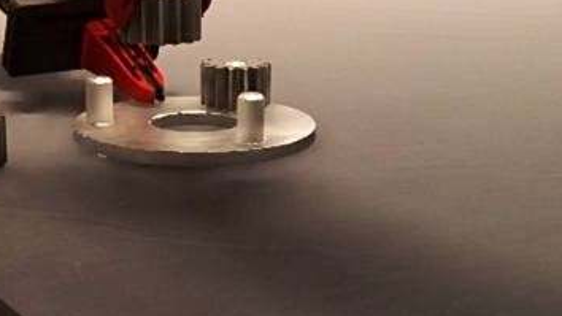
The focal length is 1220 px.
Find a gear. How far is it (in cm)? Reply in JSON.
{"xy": [161, 5], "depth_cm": 59.9}
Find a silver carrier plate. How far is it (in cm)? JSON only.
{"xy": [267, 137], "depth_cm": 66.2}
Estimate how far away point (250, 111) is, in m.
0.64
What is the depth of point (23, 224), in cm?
53.4
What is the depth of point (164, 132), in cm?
66.8
